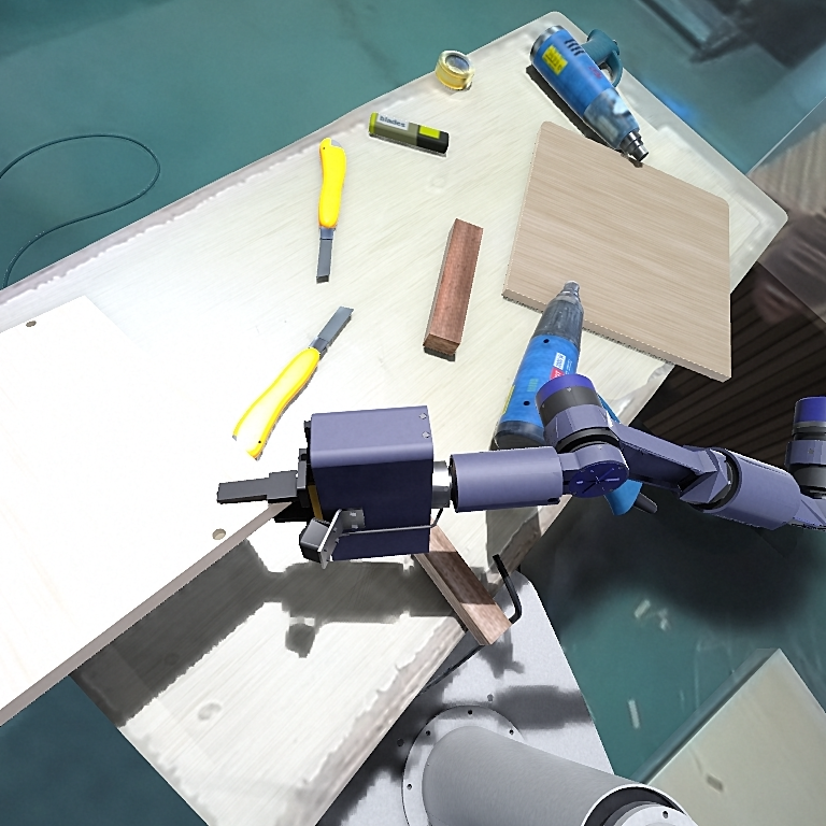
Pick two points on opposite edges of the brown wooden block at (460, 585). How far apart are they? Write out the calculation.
Actual span ≈ 3.9 cm
Edge pixels: (445, 597), (475, 575)
Span in the image = sqrt((475 - 445)^2 + (597 - 575)^2) = 37 px
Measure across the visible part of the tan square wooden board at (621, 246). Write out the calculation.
Actual span ≈ 35.1 cm
Edge pixels: (520, 206), (730, 289)
Span in the image = sqrt((730 - 520)^2 + (289 - 206)^2) = 226 px
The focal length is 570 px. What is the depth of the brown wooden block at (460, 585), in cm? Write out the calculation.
Depth = focal length * actual span / span in the image = 570 * 3.9 / 37 = 60.1 cm
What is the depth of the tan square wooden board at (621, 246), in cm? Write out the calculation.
Depth = focal length * actual span / span in the image = 570 * 35.1 / 226 = 88.5 cm
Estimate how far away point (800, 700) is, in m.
1.511
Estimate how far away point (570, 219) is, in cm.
83.7
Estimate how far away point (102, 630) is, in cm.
36.6
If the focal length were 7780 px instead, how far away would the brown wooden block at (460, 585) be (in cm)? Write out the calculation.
Depth = focal length * actual span / span in the image = 7780 * 3.9 / 37 = 820.1 cm
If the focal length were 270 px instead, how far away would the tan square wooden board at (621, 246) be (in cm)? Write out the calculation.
Depth = focal length * actual span / span in the image = 270 * 35.1 / 226 = 41.9 cm
